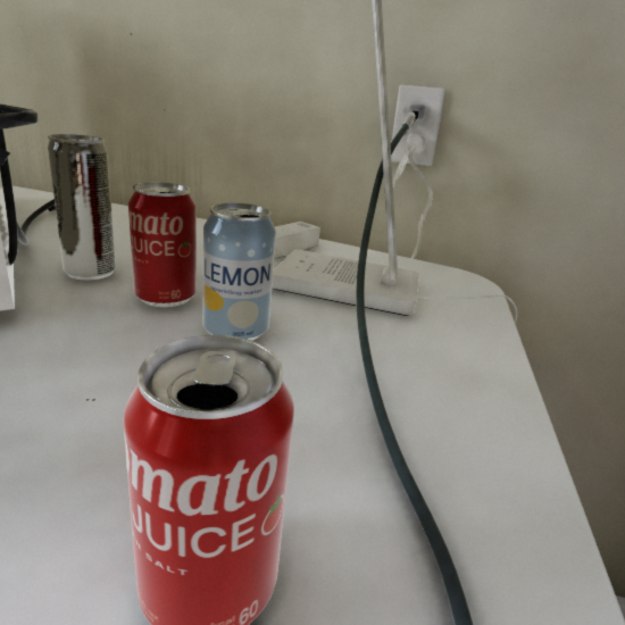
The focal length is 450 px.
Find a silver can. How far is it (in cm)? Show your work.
Pixel: (71, 173)
Edge pixels: (76, 135), (88, 279)
Size in the image = sqrt((88 - 76)^2 + (279 - 135)^2) = 144 px
True size ≈ 16.2 cm
Distance from the camera = focal length * true size / size in the image = 450 * 16.2 / 144 = 50.6 cm
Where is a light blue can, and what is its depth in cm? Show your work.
Pixel: (240, 271)
Edge pixels: (203, 271), (272, 272)
Size in the image = sqrt((272 - 203)^2 + (272 - 271)^2) = 69 px
True size ≈ 6.3 cm
Distance from the camera = focal length * true size / size in the image = 450 * 6.3 / 69 = 41.1 cm
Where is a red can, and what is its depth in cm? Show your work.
Pixel: (226, 530)
Edge pixels: (128, 480), (287, 480)
Size in the image = 287 - 128 = 159 px
True size ≈ 6.0 cm
Distance from the camera = focal length * true size / size in the image = 450 * 6.0 / 159 = 17.0 cm
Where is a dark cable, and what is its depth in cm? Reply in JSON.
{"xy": [435, 542], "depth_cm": 24.4}
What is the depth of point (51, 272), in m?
0.536
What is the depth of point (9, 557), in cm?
22.2
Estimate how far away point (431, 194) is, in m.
0.704
